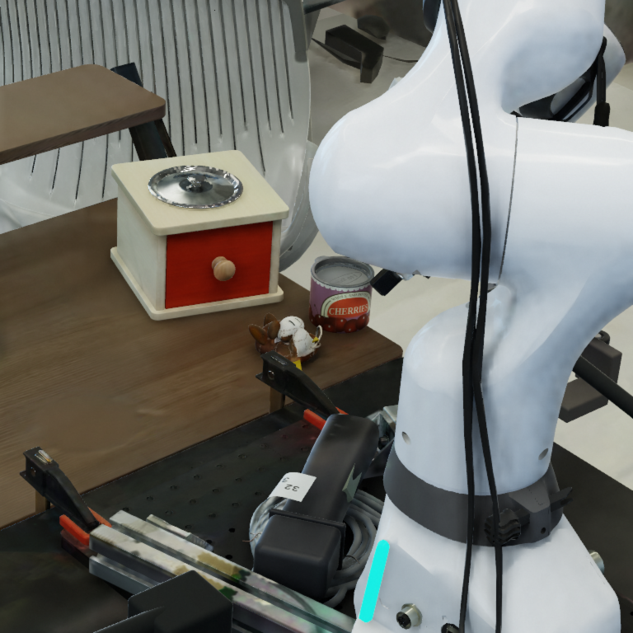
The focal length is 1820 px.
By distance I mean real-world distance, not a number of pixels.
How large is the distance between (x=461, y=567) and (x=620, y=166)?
0.982 feet

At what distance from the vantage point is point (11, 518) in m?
1.574

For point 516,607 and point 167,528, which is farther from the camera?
point 167,528

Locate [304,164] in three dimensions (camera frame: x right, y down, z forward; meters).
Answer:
(-0.018, -0.230, 2.761)

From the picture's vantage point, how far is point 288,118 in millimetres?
2451

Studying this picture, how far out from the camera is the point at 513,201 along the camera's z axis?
1133 millimetres

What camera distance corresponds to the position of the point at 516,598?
48.53 inches

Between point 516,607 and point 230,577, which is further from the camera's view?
point 230,577

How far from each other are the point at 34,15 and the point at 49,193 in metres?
0.268

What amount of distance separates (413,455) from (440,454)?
25 mm

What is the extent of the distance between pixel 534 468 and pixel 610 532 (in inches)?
12.68

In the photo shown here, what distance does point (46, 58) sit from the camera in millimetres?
2385

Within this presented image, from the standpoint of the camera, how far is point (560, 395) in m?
1.229

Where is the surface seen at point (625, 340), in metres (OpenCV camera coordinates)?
(0.562, 0.044, 3.312)

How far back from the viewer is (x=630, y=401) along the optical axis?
1521mm

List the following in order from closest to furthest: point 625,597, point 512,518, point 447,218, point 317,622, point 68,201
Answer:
point 447,218 < point 512,518 < point 317,622 < point 625,597 < point 68,201

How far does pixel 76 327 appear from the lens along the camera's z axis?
1.856 metres
